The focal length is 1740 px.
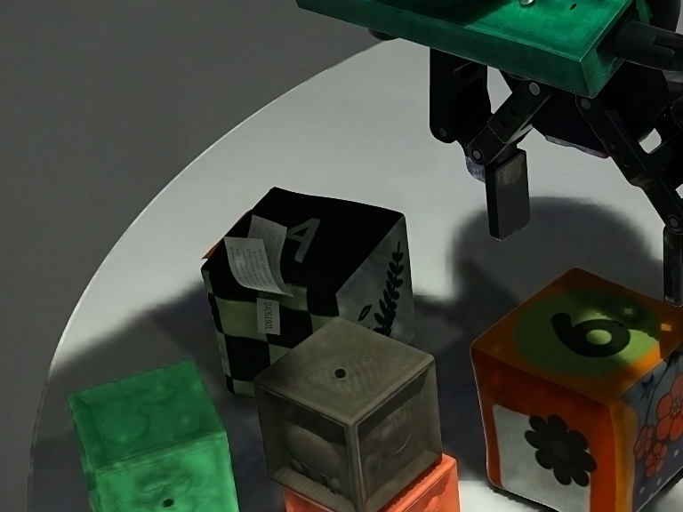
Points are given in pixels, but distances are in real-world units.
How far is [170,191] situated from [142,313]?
0.130 metres

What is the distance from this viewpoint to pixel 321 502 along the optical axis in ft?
2.353

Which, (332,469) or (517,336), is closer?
(332,469)

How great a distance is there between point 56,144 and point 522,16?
865mm

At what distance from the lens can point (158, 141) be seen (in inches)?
57.00

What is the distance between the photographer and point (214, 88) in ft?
4.797

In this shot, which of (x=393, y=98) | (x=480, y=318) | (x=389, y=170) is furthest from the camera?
(x=393, y=98)

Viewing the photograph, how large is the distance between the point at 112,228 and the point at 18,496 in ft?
0.828

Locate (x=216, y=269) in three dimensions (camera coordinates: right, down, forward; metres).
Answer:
(-0.060, 0.007, 0.834)

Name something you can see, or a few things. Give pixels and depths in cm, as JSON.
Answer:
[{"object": "dark cube", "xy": [340, 380], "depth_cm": 70.4}]

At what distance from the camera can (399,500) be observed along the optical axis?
0.721 meters

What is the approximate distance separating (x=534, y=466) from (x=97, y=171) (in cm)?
73.1

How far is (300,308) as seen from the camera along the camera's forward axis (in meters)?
0.819

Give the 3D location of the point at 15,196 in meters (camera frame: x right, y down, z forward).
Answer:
(-0.259, -0.047, 1.382)

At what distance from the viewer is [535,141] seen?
1.066m

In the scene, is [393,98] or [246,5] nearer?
[393,98]

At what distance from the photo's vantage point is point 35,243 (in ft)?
4.628

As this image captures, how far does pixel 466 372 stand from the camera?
34.46 inches
